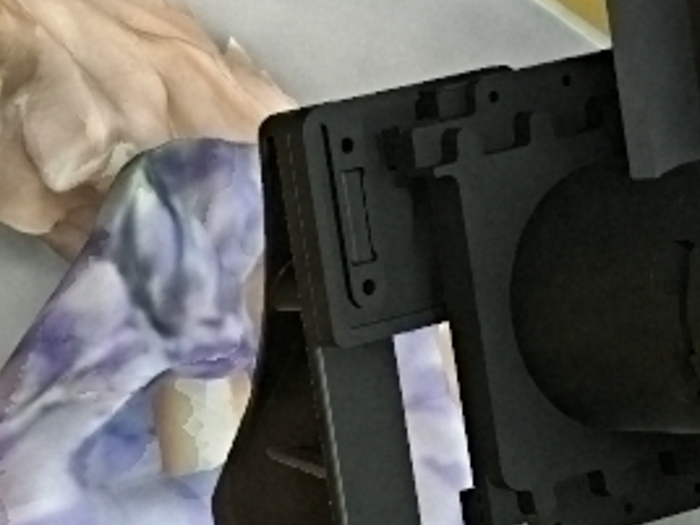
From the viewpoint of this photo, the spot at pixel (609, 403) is 130cm away.
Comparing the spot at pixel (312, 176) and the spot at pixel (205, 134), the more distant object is the spot at pixel (205, 134).
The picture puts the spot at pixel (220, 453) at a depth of 157cm.
